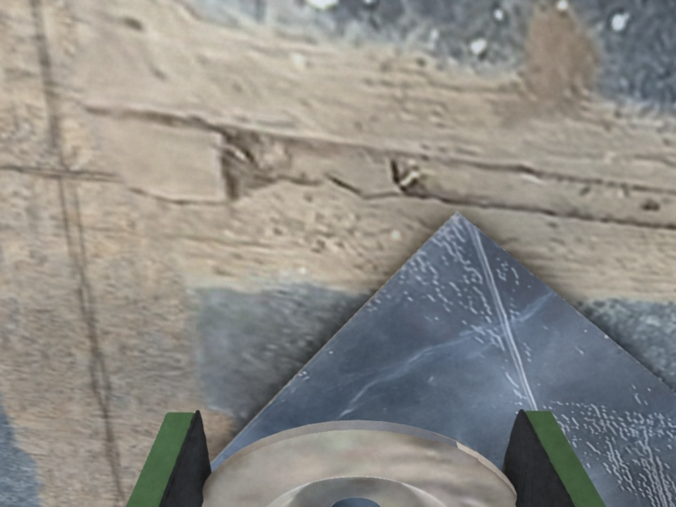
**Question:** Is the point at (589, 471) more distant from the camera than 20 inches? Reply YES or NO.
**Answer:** NO.

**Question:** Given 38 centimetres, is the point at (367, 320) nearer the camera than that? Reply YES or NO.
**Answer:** YES.

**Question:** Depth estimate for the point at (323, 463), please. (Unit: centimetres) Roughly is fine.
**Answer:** 11 centimetres.

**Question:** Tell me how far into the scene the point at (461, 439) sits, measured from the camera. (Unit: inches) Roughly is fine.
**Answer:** 9 inches.

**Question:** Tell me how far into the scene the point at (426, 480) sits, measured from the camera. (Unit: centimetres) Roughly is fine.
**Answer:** 12 centimetres.

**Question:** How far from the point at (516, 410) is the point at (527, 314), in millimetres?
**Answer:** 62 millimetres.

